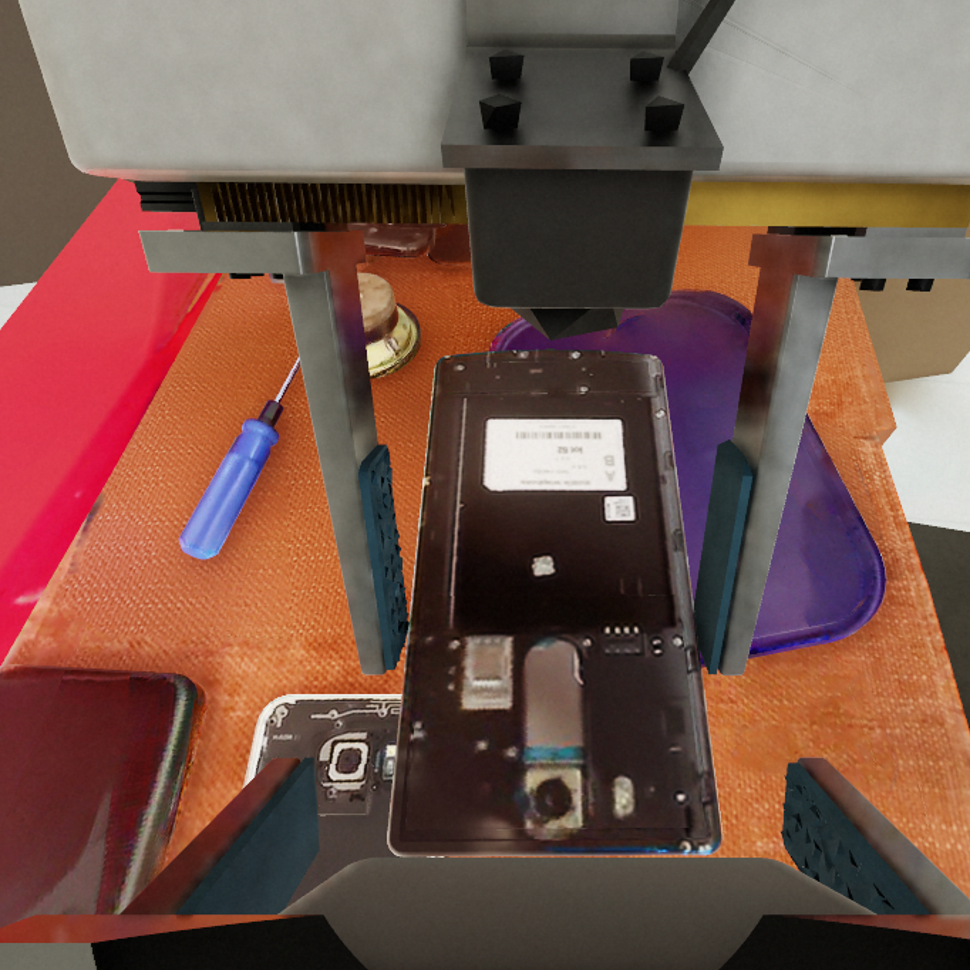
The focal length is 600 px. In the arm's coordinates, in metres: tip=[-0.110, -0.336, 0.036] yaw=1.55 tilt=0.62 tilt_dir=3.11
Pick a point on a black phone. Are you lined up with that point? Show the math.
Black phone: at (499, 690)
Spot straight below the gripper: (547, 810)
Gap right in the image ≈ -0.012 m
Gap up in the image ≈ 0.028 m
Image right, in the arm's axes = (cos(yaw), sin(yaw)) = (cos(1.55), sin(1.55)) = (0.021, 1.000)
Image up, in the arm's axes = (-sin(yaw), cos(yaw)) = (-1.000, 0.021)
Move = gap right × image right + gap up × image up = -0.012 × (0.021, 1.000) + 0.028 × (-1.000, 0.021) = (-0.028, -0.011) m
Goal = tip + move = (-0.110, -0.336) + (-0.028, -0.011) = (-0.138, -0.347) m
Length of the move = √((-0.028)² + (-0.011)²) = 0.030 m
Lined up (within 0.02 m)? 0.030 ≥ 0.02, so no
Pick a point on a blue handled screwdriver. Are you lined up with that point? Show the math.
Blue handled screwdriver: at (208, 525)
Spot straight below the gripper: (547, 810)
Gap right in the image ≈ -0.137 m
Gap up in the image ≈ 0.113 m
Image right, in the arm's axes = (cos(yaw), sin(yaw)) = (cos(1.55), sin(1.55)) = (0.021, 1.000)
Image up, in the arm's axes = (-sin(yaw), cos(yaw)) = (-1.000, 0.021)
Move = gap right × image right + gap up × image up = -0.137 × (0.021, 1.000) + 0.113 × (-1.000, 0.021) = (-0.116, -0.135) m
Goal = tip + move = (-0.110, -0.336) + (-0.116, -0.135) = (-0.226, -0.471) m
Length of the move = √((-0.116)² + (-0.135)²) = 0.178 m
Lined up (within 0.02 m)? 0.178 ≥ 0.02, so no
